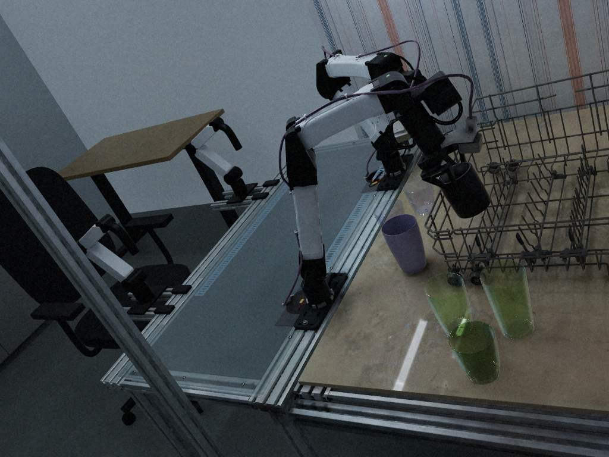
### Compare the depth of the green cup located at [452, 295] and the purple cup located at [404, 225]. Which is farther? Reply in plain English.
Looks like the purple cup.

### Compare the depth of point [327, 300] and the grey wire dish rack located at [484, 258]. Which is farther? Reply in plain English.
Looks like point [327, 300].

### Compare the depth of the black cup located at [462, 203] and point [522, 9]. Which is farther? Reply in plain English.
Looks like point [522, 9].

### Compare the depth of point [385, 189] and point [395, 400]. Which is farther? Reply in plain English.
Looks like point [385, 189].

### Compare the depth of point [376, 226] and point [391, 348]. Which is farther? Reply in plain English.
Looks like point [376, 226].

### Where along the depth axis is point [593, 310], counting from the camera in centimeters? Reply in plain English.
Estimated at 106 cm.

